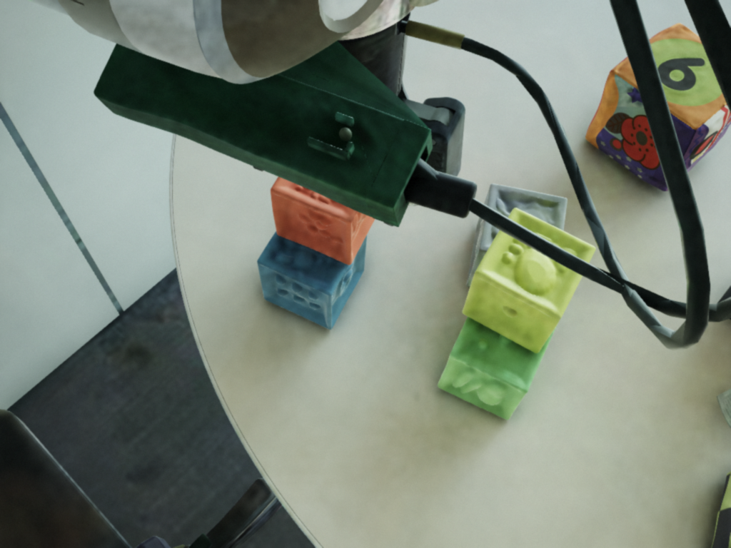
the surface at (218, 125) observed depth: 29.6cm.
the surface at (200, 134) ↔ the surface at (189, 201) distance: 28.5cm.
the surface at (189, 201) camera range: 58.0cm.
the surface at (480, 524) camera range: 47.8cm.
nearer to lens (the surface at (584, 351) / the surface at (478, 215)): The surface at (478, 215).
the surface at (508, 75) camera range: 65.0cm.
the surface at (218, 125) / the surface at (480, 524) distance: 31.0cm.
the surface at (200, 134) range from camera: 30.3cm.
